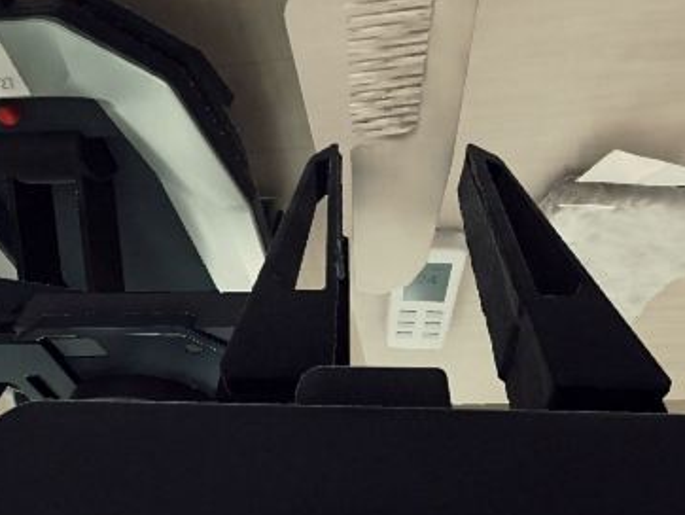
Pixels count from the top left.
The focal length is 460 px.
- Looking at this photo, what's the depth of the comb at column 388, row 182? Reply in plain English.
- I'd estimate 122 mm.
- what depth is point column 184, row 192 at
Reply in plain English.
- Maybe 636 mm.
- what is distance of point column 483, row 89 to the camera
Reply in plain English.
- Roughly 245 mm from the viewpoint.
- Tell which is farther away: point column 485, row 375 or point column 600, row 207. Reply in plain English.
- Point column 485, row 375 is the farther one.
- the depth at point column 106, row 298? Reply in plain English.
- I'd say 241 mm.
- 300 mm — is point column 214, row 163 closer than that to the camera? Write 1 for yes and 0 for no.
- 0
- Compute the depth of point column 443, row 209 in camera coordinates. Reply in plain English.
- 319 mm or so.
